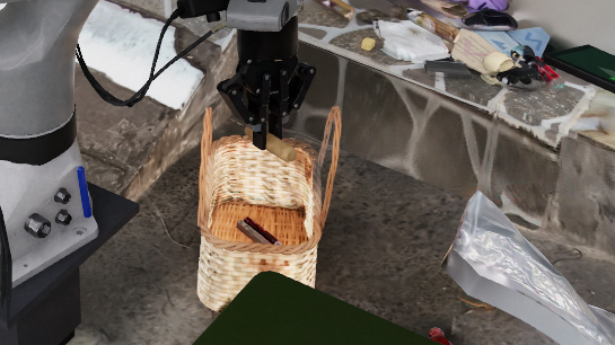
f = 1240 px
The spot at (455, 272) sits 1.5 meters from the camera.
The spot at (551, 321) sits 1.5 meters from the camera.
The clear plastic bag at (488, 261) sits 1.5 meters from the camera.
